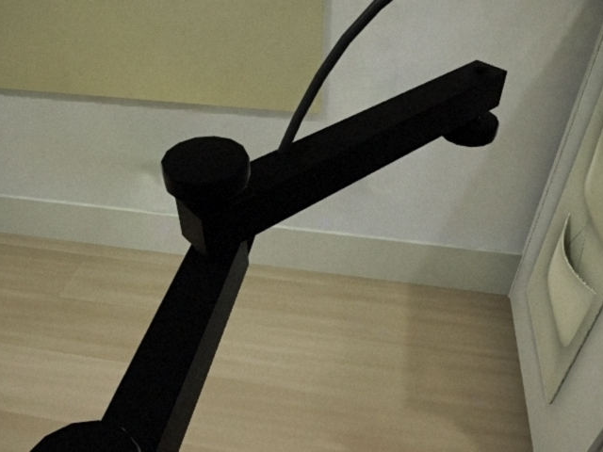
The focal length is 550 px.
Not the pixel distance, the real one: how far is the surface at (522, 123) from the surface at (566, 204) in feet? -> Roughly 0.7 ft.
Quick one: depth of the surface at (390, 204) in feet? -> The depth is 4.9 ft.
From the camera, how far is the surface at (127, 429) in feet? -> I'd say 0.5 ft.
Could you figure out which of the surface at (468, 34) and the surface at (396, 219) is farther away? -> I think the surface at (396, 219).
How far off is the surface at (193, 428) from whoever took this picture in feet? -> Roughly 4.2 ft from the viewpoint.
does the surface at (566, 204) exceed 6 ft in distance from the camera
Answer yes or no. -> no
